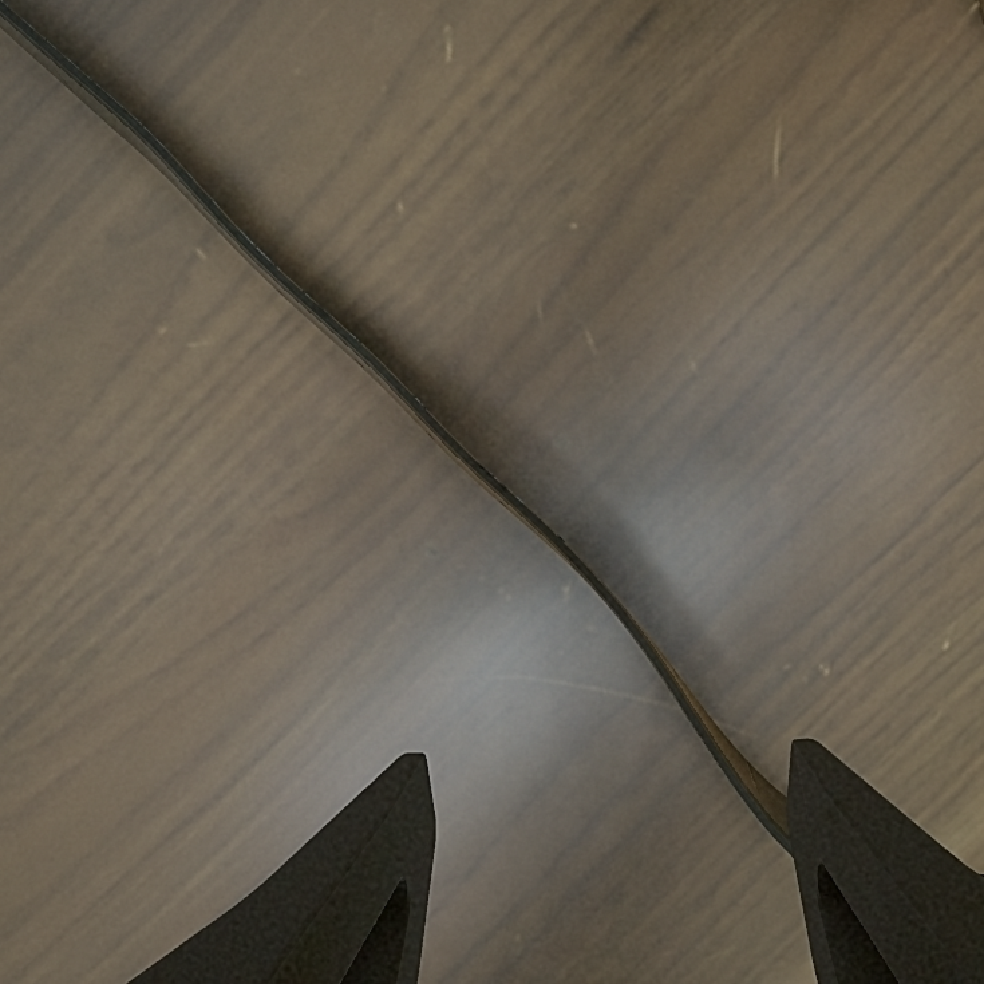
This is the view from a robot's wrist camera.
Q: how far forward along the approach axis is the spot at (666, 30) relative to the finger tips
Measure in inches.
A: 6
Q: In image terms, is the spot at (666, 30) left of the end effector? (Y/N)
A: N
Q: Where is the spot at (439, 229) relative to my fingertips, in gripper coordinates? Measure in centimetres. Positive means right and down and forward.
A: (-4, -6, 13)
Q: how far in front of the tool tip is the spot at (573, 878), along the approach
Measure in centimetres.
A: 8
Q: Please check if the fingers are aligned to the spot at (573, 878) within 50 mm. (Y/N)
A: N
